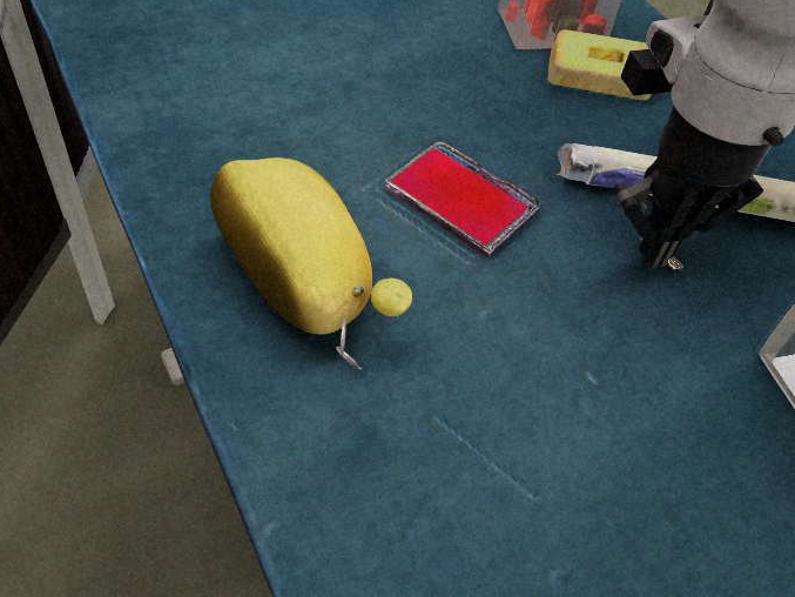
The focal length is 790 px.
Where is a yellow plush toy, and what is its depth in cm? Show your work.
Position in the image: (276, 212)
Endpoints: (235, 161), (355, 317)
Apparent size = √((355 − 235)² + (317 − 161)²) = 197 px
Actual size ≈ 16.0 cm
Distance = focal length × actual size ÷ apparent size = 790 × 16.0 ÷ 197 = 64.2 cm
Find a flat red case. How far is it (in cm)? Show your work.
Position in the image: (445, 193)
Endpoints: (410, 161), (516, 231)
Apparent size = √((516 − 410)² + (231 − 161)²) = 127 px
Actual size ≈ 12.8 cm
Distance = focal length × actual size ÷ apparent size = 790 × 12.8 ÷ 127 = 79.6 cm
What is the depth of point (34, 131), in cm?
115.2
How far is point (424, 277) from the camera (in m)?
0.706
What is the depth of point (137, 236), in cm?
72.2
